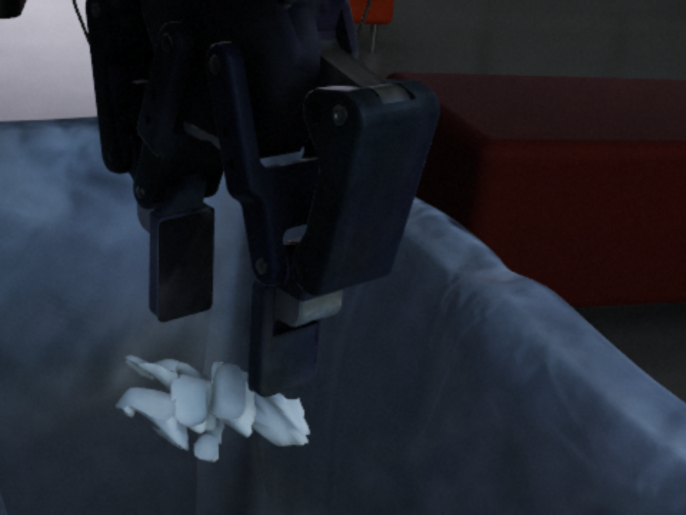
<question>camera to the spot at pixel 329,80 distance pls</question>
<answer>approx. 289 mm</answer>
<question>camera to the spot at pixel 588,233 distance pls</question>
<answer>approx. 1960 mm</answer>
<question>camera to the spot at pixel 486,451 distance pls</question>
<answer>approx. 403 mm</answer>
